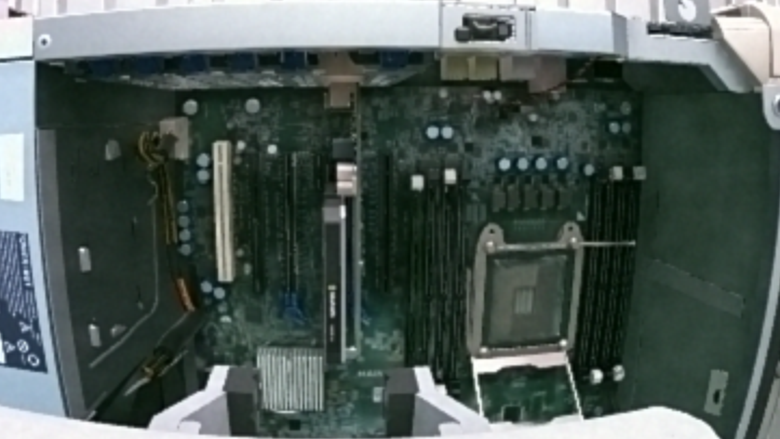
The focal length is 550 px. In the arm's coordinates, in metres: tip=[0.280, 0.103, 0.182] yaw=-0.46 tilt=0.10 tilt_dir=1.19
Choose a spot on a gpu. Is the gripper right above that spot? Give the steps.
Gpu: at (335, 355)
Spot straight below the gripper: (326, 288)
Gap right in the image ≈ 0.004 m
Gap up in the image ≈ -0.038 m
Image right, in the arm's axes = (cos(yaw), sin(yaw)) = (cos(-0.46), sin(-0.46)) = (0.896, -0.444)
Image up, in the arm's axes = (-sin(yaw), cos(yaw)) = (0.444, 0.896)
Move = gap right · image right + gap up · image up = 0.004 · (0.896, -0.444) + (-0.038) · (0.444, 0.896) = (-0.013, -0.036) m
New position = tip + move = (0.280, 0.103) + (-0.013, -0.036) = (0.267, 0.067) m
Distance to move = √((-0.013)² + (-0.036)²) = 0.038 m
Lined up (within 0.02 m)? 0.038 ≥ 0.02, so no
